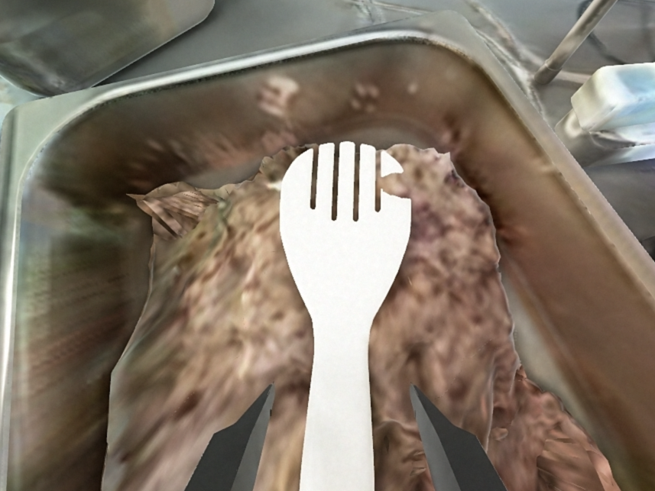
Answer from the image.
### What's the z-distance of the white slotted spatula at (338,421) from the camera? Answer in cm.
12.5cm.

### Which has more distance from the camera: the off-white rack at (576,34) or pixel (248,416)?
The off-white rack at (576,34).

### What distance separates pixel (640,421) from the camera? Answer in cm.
11.8cm.

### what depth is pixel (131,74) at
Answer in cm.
28.6cm.

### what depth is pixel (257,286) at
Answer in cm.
15.6cm.

